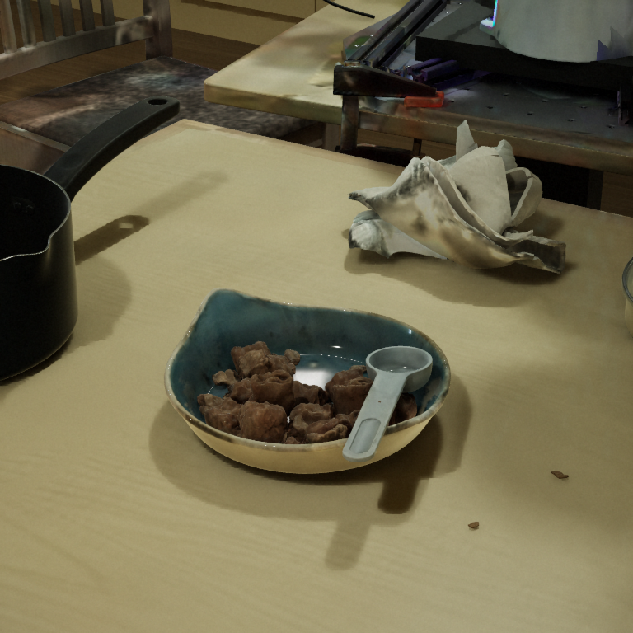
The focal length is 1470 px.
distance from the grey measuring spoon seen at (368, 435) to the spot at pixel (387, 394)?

Close to 0.051 m.

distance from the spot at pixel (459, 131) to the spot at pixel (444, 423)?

Close to 0.335 m.

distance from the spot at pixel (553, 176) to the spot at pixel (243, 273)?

Close to 0.472 m.

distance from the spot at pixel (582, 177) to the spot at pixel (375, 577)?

Close to 0.770 m.

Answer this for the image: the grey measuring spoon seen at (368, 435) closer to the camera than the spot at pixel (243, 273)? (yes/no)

Yes

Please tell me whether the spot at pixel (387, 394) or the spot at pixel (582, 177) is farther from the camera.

The spot at pixel (582, 177) is the more distant one.

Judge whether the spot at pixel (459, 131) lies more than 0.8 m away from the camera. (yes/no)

Yes

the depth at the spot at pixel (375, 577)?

Estimated at 0.805 m.

